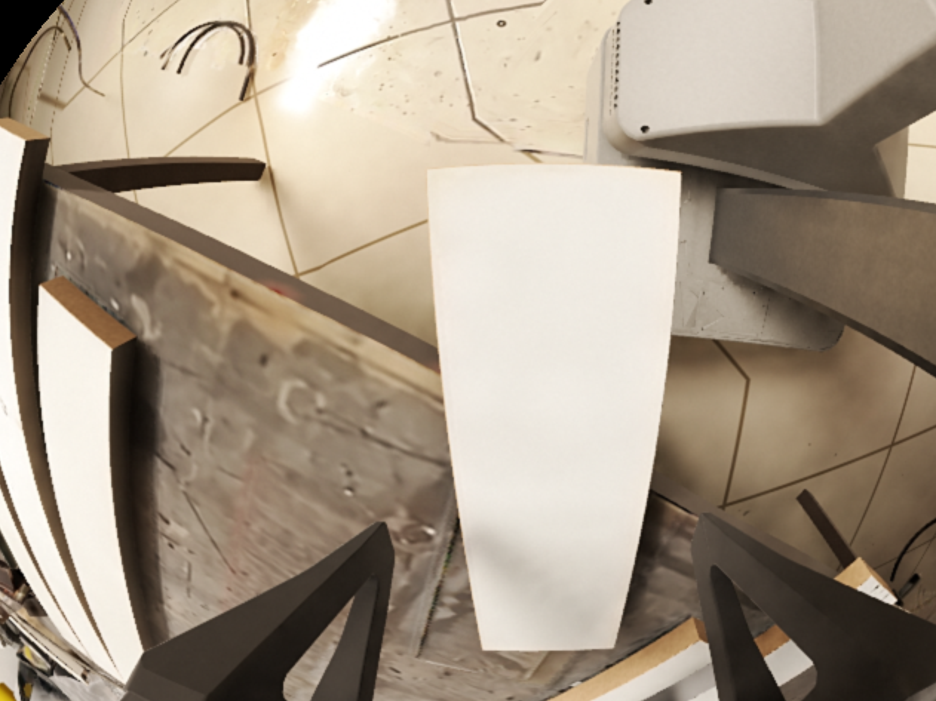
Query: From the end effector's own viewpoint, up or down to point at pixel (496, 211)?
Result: up
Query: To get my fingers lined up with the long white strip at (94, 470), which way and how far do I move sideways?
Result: left by 21.5 cm
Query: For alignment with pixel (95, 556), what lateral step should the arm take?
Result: left by 28.1 cm
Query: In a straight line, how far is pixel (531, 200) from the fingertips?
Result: 8.6 cm
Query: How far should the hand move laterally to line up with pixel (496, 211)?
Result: left by 1.1 cm
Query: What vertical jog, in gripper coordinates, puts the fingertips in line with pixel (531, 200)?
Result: up by 8.4 cm
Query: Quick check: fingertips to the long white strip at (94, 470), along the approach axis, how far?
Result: 1.8 cm
